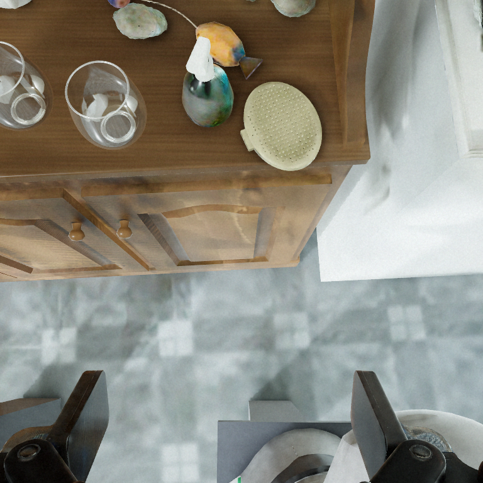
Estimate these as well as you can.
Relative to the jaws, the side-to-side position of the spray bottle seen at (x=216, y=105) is 1.0 inches left.
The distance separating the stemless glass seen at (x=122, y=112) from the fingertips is 16.1 inches.
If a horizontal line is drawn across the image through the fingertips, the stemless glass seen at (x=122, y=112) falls above it.
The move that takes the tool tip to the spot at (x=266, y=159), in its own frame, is 1.4 inches right, 1.0 inches up and 17.1 inches forward.
